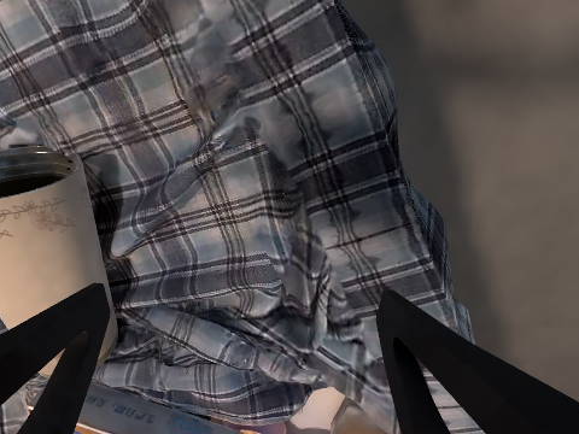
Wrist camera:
**What's the extra depth of the surface at (146,357) beyond the surface at (360,125)?
Options: 44.2 cm | 20.7 cm | 9.7 cm**
9.7 cm

**What's the z-distance of the surface at (311,385) from the camera?
Options: 49.0 cm | 30.2 cm | 79.6 cm | 129.4 cm**
30.2 cm

**Identify whichever of the surface at (89,299) and the surface at (341,349) lies farther from the camera.
Options: the surface at (341,349) | the surface at (89,299)**
the surface at (341,349)

**What's the camera's distance to the surface at (390,271)?
Options: 13.5 cm | 24.2 cm**
24.2 cm

